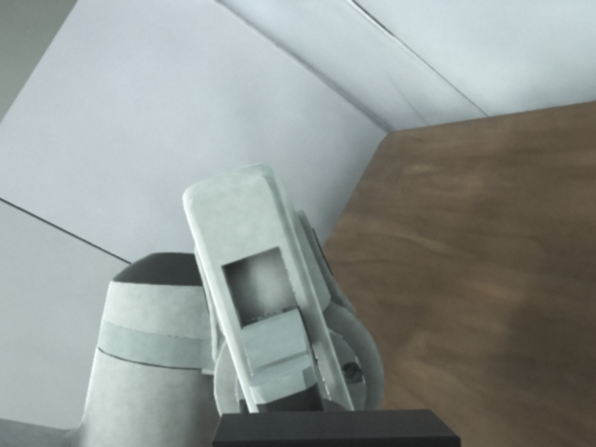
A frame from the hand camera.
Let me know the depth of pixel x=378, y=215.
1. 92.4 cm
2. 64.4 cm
2
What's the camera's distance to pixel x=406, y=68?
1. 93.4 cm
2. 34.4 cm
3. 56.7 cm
3
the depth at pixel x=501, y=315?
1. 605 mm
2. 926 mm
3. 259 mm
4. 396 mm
4
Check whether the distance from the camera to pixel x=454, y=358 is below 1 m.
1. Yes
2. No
1
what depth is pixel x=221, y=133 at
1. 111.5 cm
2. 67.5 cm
2
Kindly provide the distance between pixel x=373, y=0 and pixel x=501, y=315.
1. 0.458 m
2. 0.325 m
2
